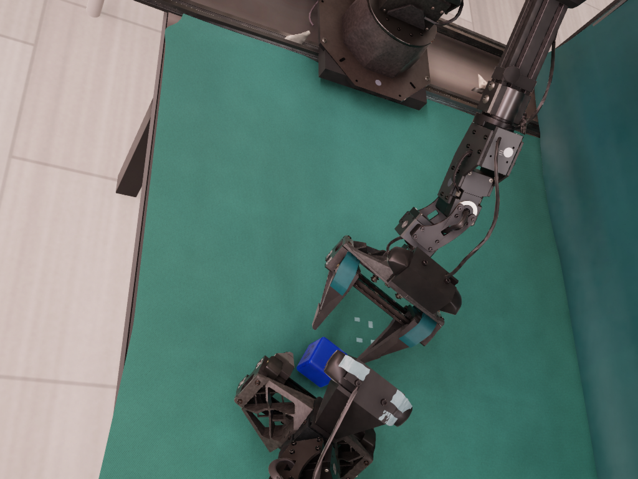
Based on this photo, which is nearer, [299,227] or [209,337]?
[209,337]

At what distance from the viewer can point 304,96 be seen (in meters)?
0.96

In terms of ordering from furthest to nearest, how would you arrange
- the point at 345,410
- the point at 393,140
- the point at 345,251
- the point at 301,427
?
1. the point at 393,140
2. the point at 345,251
3. the point at 301,427
4. the point at 345,410

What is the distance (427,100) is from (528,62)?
0.41 meters

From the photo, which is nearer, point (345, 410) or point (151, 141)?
point (345, 410)

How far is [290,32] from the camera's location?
1.00 meters

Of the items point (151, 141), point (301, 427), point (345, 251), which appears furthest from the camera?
point (151, 141)

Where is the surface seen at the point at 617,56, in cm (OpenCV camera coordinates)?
(51.3, -31.5, 110.8)

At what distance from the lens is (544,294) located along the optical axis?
1036 mm

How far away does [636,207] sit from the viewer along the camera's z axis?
1005 mm

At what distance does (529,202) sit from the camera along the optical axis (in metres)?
1.11

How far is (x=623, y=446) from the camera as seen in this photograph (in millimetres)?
924

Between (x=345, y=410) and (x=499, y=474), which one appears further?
(x=499, y=474)

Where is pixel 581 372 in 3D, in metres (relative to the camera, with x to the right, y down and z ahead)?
(0.407, 0.206, 0.999)

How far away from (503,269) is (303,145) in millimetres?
373

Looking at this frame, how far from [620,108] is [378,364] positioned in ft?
2.04

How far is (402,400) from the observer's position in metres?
0.58

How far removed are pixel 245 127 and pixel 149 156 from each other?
148mm

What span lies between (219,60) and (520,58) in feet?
1.40

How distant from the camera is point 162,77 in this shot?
85.6 cm

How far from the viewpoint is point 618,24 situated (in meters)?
1.12

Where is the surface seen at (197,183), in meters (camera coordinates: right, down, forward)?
(-0.154, -0.071, 0.816)

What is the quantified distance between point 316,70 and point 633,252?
56.3 cm
